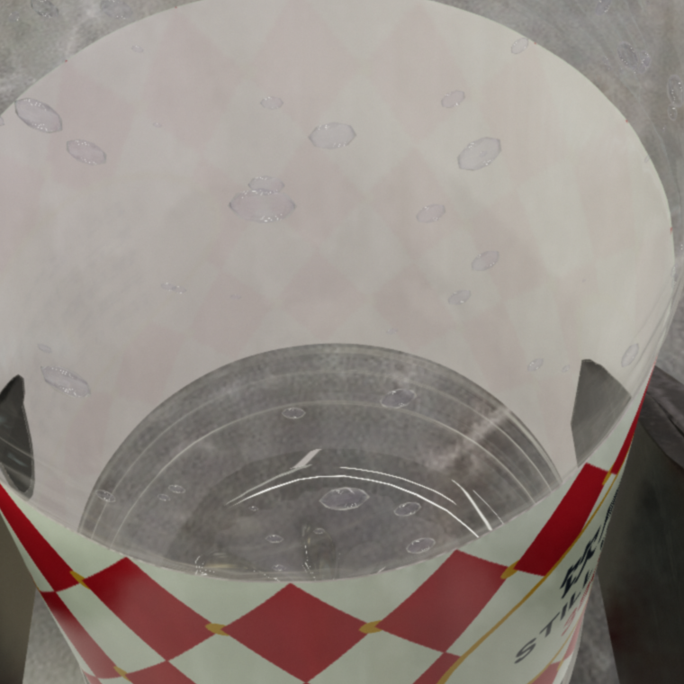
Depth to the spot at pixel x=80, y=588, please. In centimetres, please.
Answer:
10.7cm
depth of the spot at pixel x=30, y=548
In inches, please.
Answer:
4.3in
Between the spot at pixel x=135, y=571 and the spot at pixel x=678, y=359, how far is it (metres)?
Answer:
0.148m
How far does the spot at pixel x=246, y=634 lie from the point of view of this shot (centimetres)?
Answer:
10.2cm
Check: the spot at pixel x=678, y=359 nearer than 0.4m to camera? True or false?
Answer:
true
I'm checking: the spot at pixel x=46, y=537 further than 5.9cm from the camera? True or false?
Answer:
true
